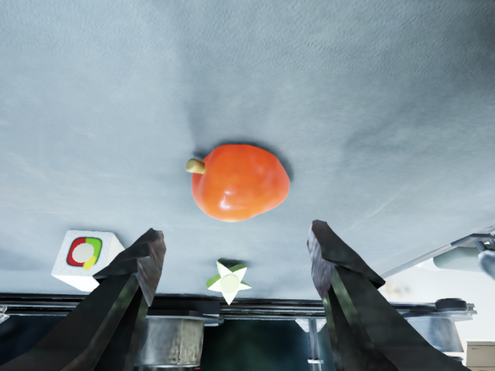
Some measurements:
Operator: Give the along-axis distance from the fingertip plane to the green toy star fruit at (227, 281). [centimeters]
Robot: 8.5 centimeters
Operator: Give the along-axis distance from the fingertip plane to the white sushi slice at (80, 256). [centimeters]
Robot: 5.4 centimeters
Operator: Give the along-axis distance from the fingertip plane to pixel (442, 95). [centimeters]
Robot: 1.6 centimeters
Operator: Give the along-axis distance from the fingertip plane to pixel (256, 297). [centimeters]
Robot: 20.2 centimeters
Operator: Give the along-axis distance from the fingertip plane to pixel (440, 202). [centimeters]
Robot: 5.1 centimeters
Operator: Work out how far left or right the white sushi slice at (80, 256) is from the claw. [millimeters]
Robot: left: 129 millimeters
